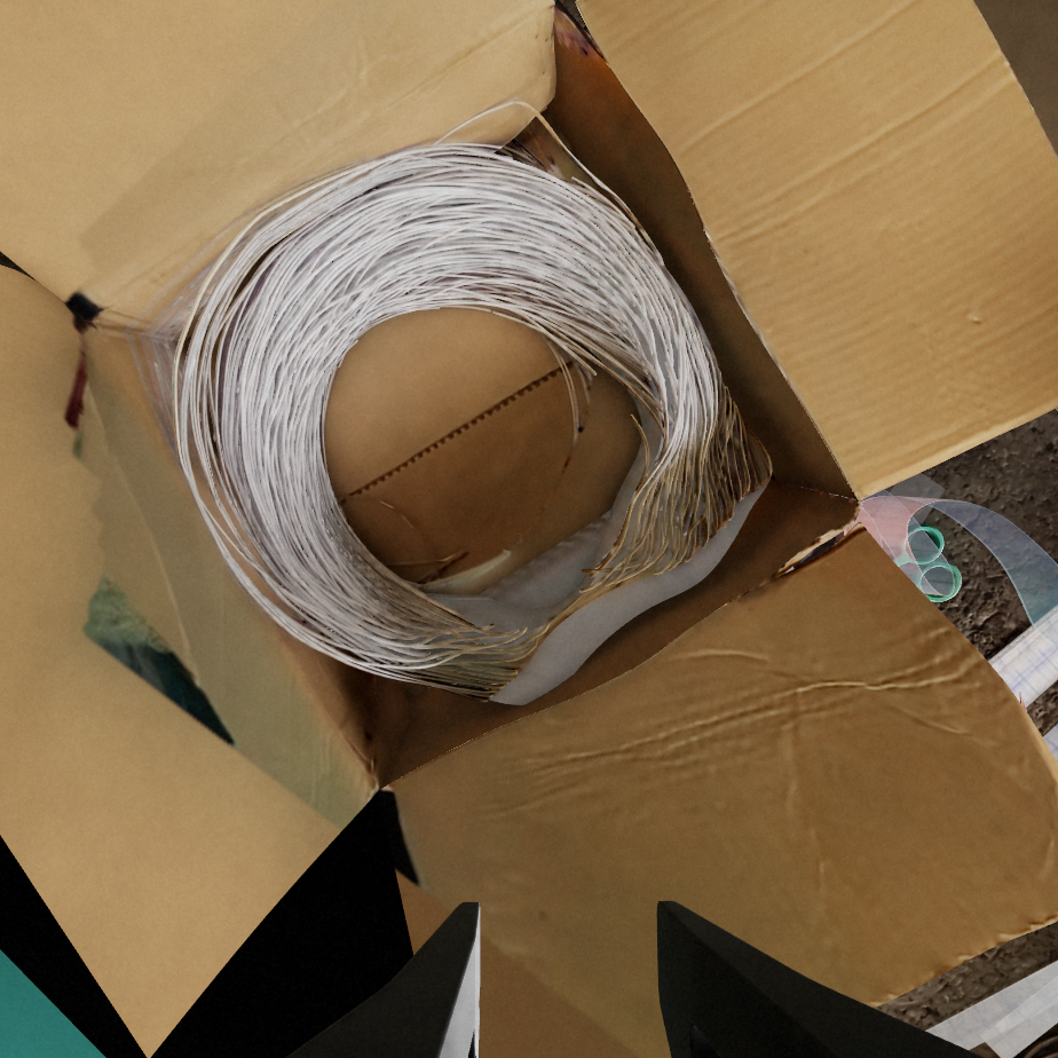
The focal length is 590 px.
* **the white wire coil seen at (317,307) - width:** 293 mm
